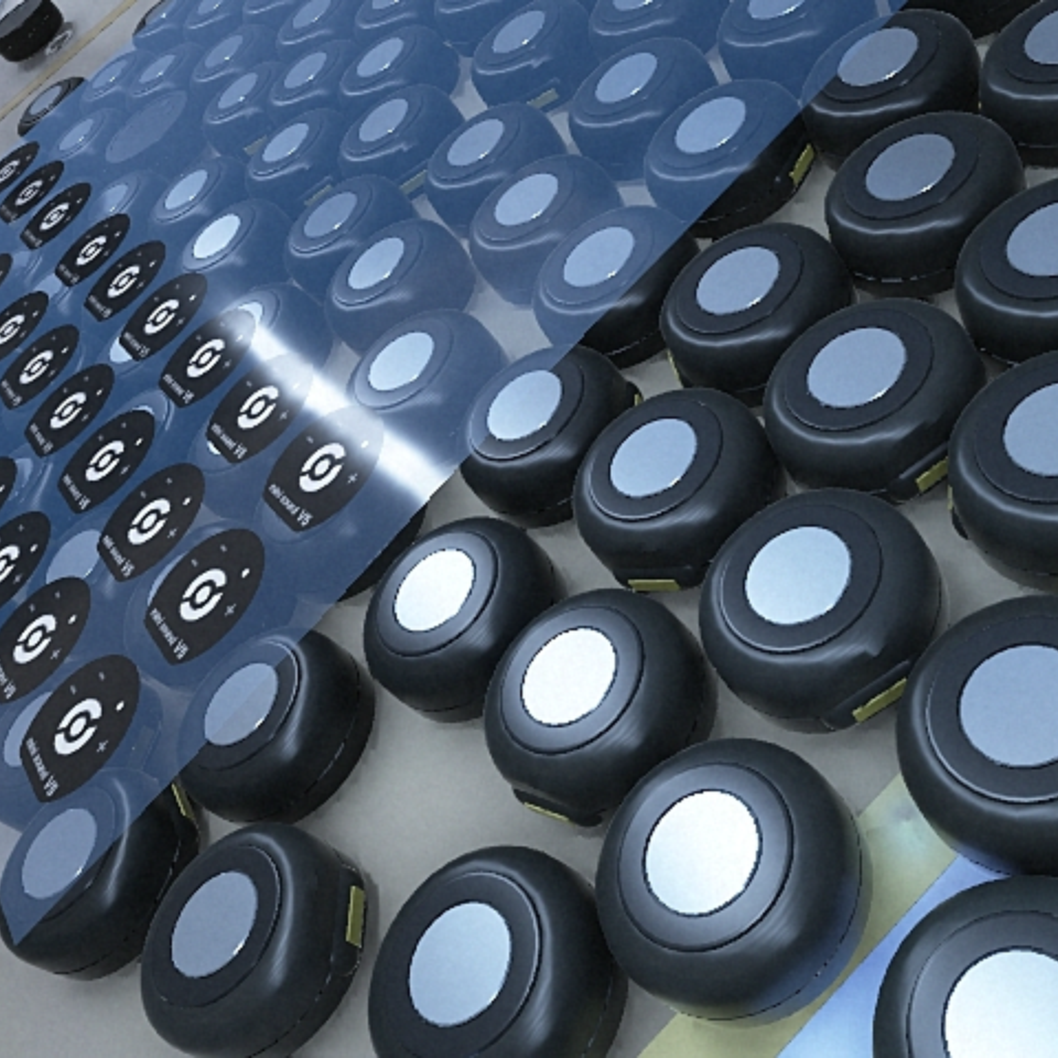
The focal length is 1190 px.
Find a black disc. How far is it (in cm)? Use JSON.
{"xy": [38, 186], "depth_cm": 32.7}
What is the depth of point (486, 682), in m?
0.161
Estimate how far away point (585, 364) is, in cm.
18.1
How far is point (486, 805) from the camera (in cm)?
15.8
